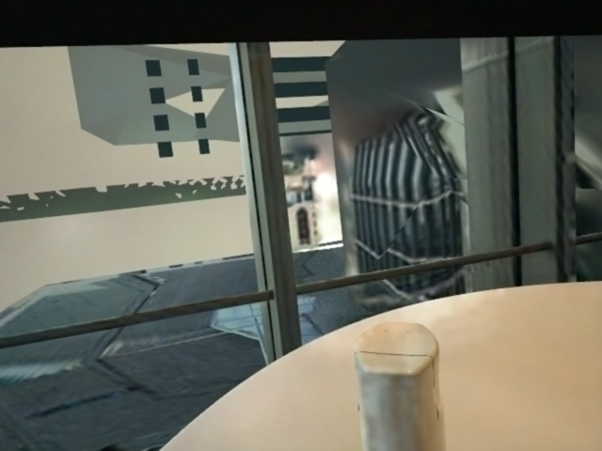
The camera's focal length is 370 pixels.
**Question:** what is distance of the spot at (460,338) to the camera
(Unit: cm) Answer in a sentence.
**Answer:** The spot at (460,338) sits about 40.0cm away.

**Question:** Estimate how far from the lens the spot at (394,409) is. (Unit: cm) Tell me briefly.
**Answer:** 11.9cm from the camera.

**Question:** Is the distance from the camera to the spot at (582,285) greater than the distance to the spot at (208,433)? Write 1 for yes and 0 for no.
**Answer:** 1

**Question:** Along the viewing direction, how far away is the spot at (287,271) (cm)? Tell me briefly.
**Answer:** About 107.2cm.

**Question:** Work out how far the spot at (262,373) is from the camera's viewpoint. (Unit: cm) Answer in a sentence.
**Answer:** I'd estimate 37.2cm.

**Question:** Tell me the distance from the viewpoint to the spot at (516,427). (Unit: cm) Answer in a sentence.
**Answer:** That's 25.6cm.

